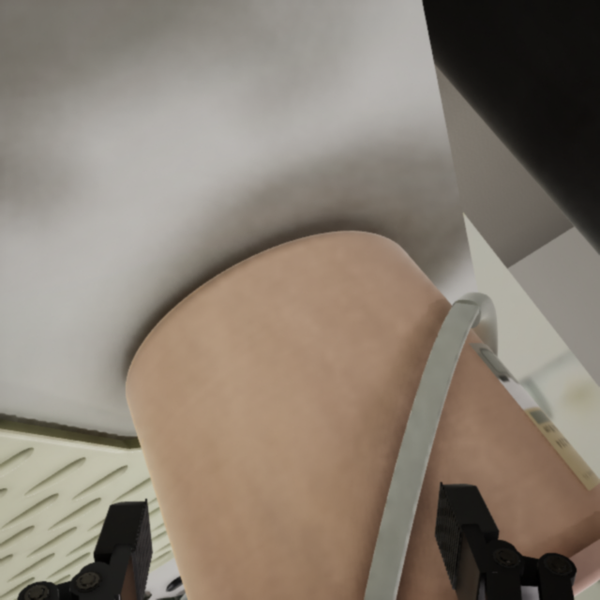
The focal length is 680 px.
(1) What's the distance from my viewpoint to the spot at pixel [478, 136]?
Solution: Around 176.0 cm.
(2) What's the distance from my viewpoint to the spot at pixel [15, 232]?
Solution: Around 20.2 cm.
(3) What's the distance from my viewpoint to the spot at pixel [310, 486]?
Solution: Around 21.6 cm.
